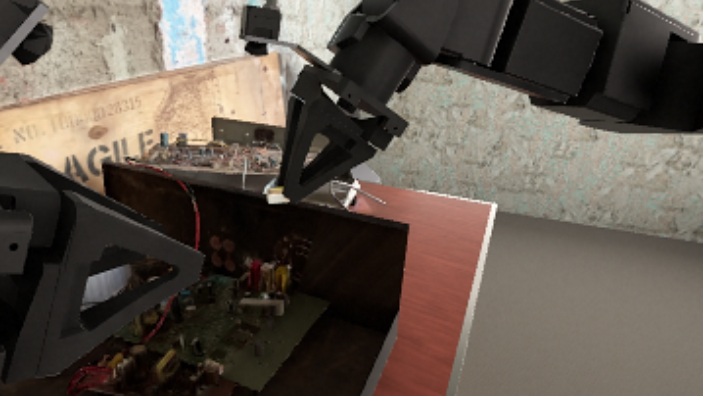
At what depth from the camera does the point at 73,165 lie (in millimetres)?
803

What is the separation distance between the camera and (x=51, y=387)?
397 millimetres

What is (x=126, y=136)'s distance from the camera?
92.3cm

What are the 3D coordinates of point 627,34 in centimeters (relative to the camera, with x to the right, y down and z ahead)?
(24.2, -14.6, 43.6)

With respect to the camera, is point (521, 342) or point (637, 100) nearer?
point (637, 100)

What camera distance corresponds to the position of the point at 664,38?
0.47 m

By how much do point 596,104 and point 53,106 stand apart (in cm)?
79.3

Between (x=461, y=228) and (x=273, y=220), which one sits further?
(x=461, y=228)

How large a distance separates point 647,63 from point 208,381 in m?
0.49

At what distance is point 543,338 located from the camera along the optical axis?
1817 millimetres

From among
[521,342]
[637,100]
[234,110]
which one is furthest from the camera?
[521,342]

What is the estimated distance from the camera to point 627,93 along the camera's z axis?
0.45 metres

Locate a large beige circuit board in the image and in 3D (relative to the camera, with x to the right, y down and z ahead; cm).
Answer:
(181,161), at (-27.5, -5.8, 72.5)

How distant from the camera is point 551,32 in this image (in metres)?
0.41

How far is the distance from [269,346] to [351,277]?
10.9 cm

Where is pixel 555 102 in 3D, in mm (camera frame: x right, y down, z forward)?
(195, -93, 474)

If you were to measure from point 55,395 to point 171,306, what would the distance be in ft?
0.39

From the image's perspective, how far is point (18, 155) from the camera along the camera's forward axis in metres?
0.20
